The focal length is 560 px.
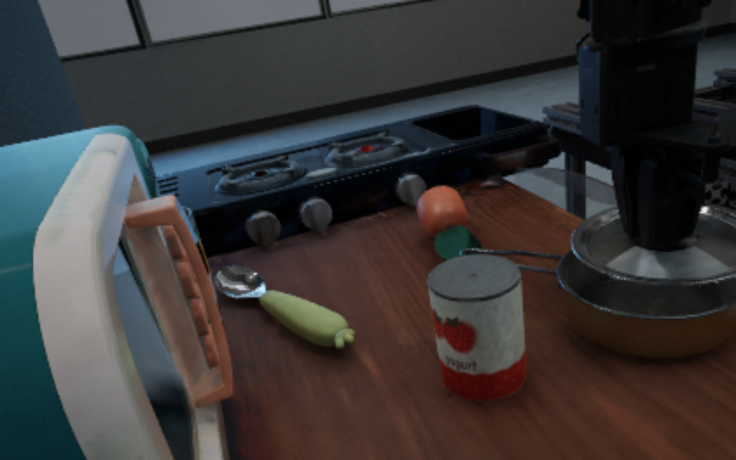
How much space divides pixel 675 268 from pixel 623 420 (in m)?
0.084

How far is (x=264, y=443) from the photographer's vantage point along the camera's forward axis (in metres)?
0.275

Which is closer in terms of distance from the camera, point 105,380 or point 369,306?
point 105,380

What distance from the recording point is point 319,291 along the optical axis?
1.352ft

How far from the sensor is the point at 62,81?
0.664 meters

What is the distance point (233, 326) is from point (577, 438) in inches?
9.27

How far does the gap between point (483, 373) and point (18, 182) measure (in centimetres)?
20.1

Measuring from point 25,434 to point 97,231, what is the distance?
1.84 inches

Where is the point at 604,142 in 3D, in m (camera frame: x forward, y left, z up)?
(0.264, -0.113, 0.042)

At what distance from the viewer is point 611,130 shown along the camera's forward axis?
26.1 centimetres

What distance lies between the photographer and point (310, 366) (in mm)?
327

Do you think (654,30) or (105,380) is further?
(654,30)

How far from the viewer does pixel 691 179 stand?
0.247 m

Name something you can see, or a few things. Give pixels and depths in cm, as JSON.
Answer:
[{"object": "green handled spoon", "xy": [298, 315], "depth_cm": 35.3}, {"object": "dark blue toy stove", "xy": [444, 147], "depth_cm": 55.3}]

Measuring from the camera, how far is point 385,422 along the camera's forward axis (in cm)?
27.3

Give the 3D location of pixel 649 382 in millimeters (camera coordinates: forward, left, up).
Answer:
(264, -138, -74)

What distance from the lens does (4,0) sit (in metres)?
0.535

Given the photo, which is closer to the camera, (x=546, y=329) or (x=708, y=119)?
(x=546, y=329)
